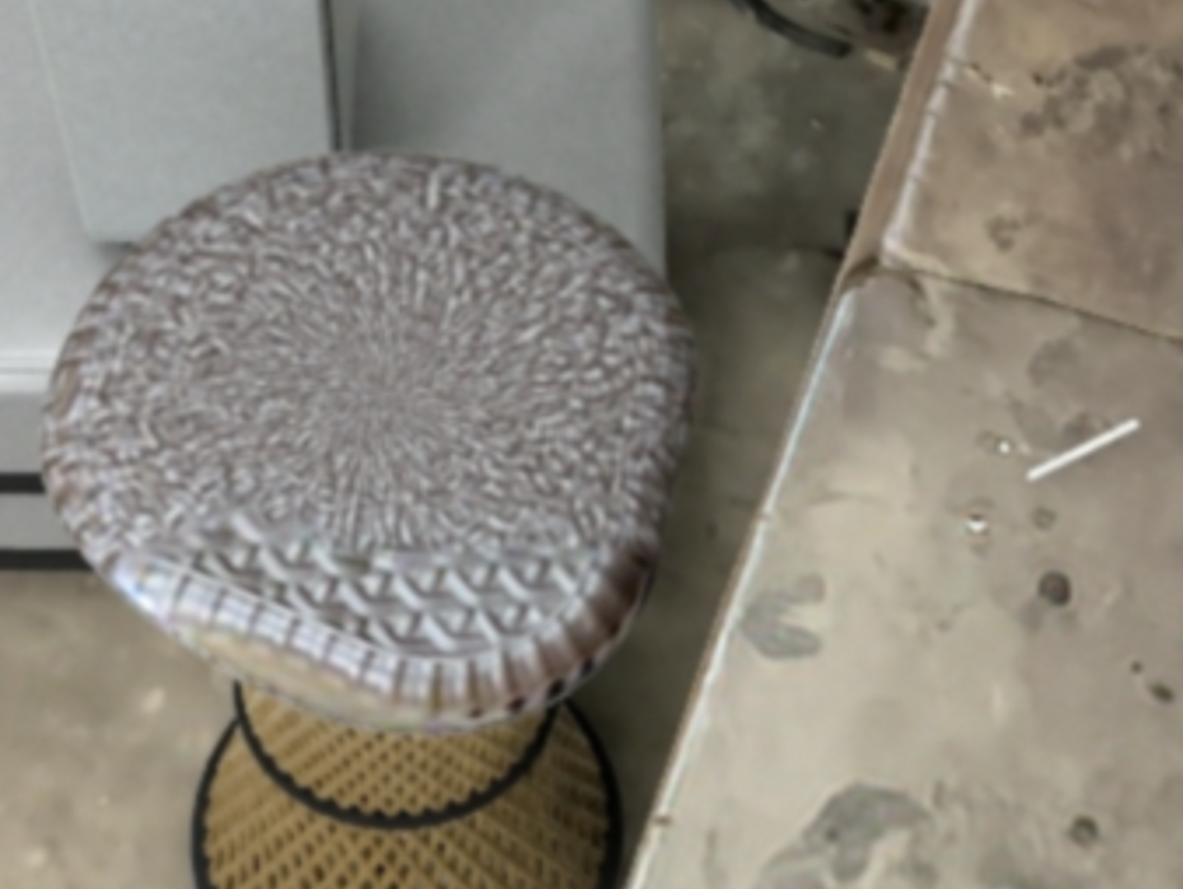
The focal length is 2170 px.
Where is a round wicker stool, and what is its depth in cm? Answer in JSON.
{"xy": [295, 414], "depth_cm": 97.4}
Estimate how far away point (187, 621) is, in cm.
93.3
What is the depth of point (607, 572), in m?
0.937
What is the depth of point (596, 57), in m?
1.392
